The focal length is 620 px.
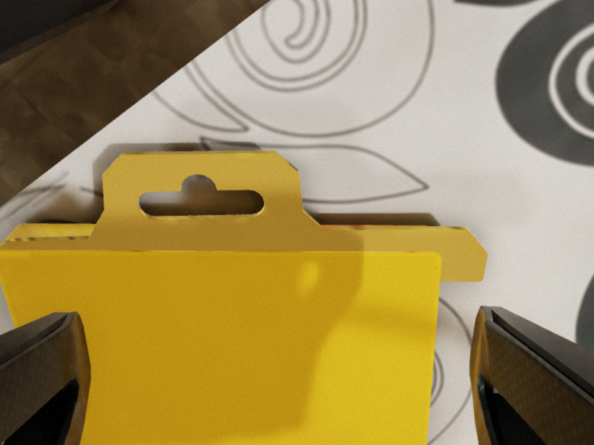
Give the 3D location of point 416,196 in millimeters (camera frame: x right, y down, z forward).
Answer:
(30, -6, 154)

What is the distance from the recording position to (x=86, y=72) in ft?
3.145

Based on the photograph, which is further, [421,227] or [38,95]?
[38,95]

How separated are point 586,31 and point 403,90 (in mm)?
41

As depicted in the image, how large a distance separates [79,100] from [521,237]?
93.4cm

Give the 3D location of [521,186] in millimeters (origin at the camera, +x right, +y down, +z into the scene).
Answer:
(55, -9, 152)

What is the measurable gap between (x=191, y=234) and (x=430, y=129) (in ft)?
0.201

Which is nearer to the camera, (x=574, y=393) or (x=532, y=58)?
(x=574, y=393)

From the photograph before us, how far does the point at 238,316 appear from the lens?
6.03 inches

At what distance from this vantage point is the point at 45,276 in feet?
0.488

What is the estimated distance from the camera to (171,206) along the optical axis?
0.156m

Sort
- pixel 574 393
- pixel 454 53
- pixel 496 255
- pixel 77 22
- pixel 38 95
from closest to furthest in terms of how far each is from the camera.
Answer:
pixel 574 393
pixel 454 53
pixel 496 255
pixel 77 22
pixel 38 95

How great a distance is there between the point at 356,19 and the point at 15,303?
0.106 m

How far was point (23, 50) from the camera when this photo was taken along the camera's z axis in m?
0.627

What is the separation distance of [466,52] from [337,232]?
0.050 metres

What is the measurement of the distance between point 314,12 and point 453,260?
0.212 ft

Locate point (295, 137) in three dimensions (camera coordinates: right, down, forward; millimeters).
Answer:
(0, -20, 147)

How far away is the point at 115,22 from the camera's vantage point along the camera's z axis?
0.924m

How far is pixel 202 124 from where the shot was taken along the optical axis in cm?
14.6

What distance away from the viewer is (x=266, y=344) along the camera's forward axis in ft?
0.515

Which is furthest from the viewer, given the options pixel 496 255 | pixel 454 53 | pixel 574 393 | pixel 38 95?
pixel 38 95

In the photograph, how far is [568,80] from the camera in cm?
14.0

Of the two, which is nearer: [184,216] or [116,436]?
[184,216]
